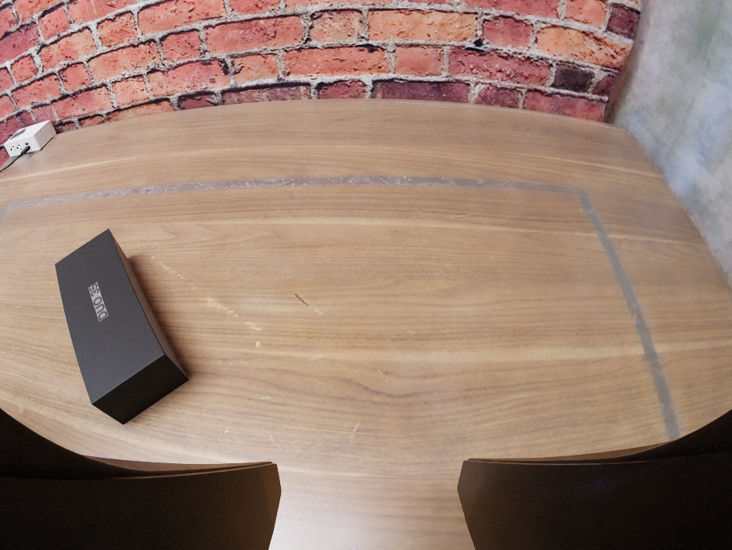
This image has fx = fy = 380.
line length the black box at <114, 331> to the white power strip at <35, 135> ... 73.1cm.
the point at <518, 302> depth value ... 38.1cm.
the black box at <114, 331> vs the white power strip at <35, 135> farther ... The white power strip.
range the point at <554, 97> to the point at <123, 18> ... 84.9cm.
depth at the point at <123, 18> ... 50.5cm.
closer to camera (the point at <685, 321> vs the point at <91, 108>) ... The point at <685, 321>.
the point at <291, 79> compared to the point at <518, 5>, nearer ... The point at <518, 5>.
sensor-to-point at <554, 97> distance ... 63.5cm.
